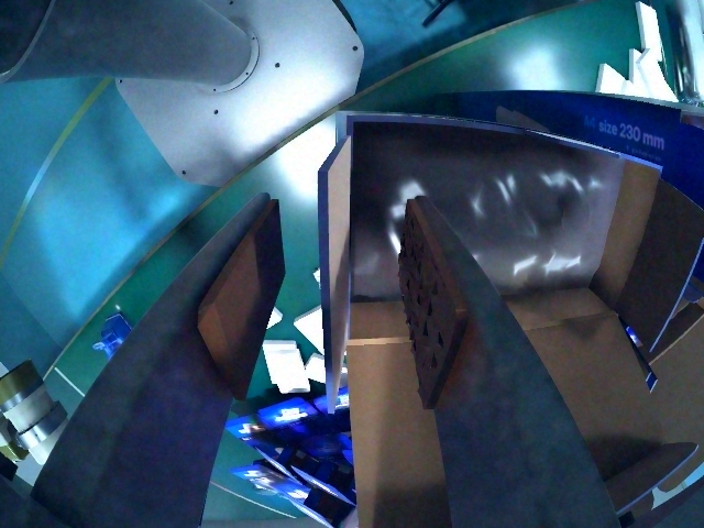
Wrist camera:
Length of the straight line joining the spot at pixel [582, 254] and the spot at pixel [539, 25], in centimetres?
46.8
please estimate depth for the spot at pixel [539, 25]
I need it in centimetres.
30.8
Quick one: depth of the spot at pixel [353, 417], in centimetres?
8.2
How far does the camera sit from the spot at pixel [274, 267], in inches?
3.1
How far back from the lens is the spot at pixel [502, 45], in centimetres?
33.1
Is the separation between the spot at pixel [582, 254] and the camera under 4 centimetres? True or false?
False.
